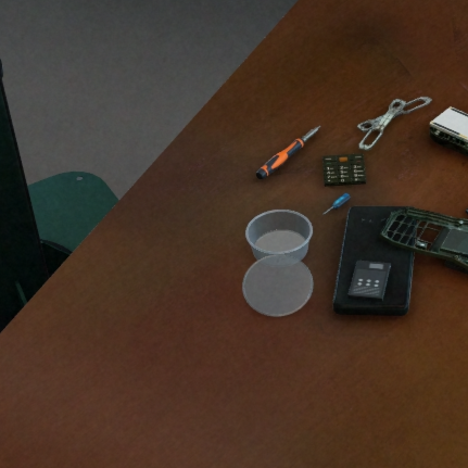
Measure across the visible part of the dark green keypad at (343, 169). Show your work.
True span: about 4.7 cm
Opposite edges: (323, 171), (364, 168)
Span in pixels = sqrt((364 - 323)^2 + (171 - 168)^2) = 41 px
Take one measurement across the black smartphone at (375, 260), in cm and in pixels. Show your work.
True span: about 7.7 cm
Opposite edges: (339, 257), (413, 264)
Span in pixels = sqrt((413 - 339)^2 + (264 - 257)^2) = 74 px
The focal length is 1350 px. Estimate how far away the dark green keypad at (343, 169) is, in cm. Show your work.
Distance from the camera = focal length * true span / span in pixels = 1350 * 4.7 / 41 = 154.8 cm
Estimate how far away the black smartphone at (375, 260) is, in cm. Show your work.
Distance from the camera = focal length * true span / span in pixels = 1350 * 7.7 / 74 = 140.5 cm
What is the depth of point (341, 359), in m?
1.323
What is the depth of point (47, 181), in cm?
240.3
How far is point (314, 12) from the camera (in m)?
1.786
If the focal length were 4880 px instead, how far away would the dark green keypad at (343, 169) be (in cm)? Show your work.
Distance from the camera = focal length * true span / span in pixels = 4880 * 4.7 / 41 = 559.4 cm
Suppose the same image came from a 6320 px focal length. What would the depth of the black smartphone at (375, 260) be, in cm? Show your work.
Distance from the camera = focal length * true span / span in pixels = 6320 * 7.7 / 74 = 657.6 cm
